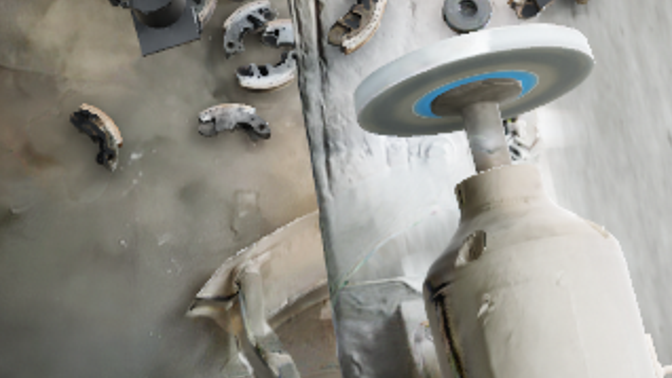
the grey grinding wheel seen at (491, 93) distance from lens: 1.6 meters
est. distance the spot at (70, 241) to the beige grinder motor seen at (575, 368): 0.9 meters
camera-nearest of the beige grinder motor seen at (575, 368) and the spot at (178, 326): the beige grinder motor seen at (575, 368)
